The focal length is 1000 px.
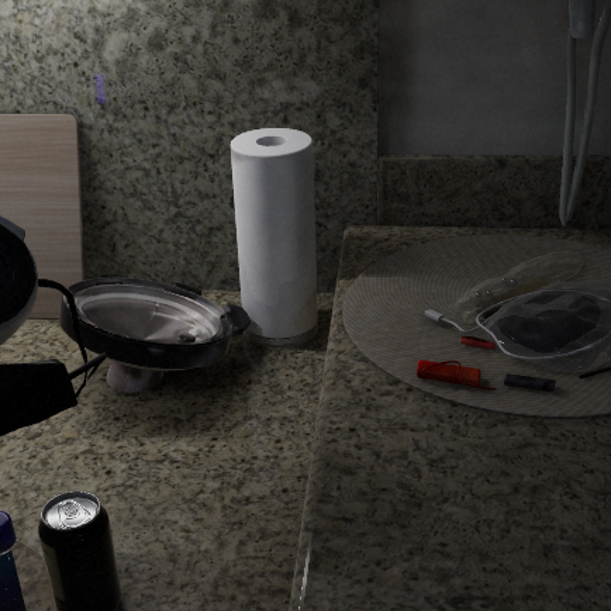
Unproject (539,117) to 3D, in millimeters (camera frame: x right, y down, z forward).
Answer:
(326, -261, 1401)

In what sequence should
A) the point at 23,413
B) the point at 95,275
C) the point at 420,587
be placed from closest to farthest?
the point at 23,413 → the point at 420,587 → the point at 95,275

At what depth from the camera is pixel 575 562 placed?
33.58 inches

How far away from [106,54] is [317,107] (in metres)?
0.303

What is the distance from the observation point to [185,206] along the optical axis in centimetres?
150.1

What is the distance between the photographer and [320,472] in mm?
973

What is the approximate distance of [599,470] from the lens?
3.157 ft

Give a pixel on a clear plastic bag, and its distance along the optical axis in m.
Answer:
(565, 328), 1.145 m

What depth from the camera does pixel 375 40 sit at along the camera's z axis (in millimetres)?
1354

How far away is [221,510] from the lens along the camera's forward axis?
1.102 m

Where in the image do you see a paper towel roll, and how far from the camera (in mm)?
[263, 241], 1328 mm

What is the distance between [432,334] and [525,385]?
0.499ft

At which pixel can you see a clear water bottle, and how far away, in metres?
(30,610), 0.843 metres

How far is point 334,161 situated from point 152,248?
31.7cm

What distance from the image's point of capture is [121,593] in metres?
0.994

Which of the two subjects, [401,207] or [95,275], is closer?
[401,207]

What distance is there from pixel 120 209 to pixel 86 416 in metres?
0.376

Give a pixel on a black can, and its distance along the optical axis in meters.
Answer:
[80, 599], 0.932 meters

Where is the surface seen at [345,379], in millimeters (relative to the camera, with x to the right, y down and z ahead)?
(45, 83, 1119)

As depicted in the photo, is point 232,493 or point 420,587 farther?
point 232,493

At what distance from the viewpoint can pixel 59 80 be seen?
56.20 inches
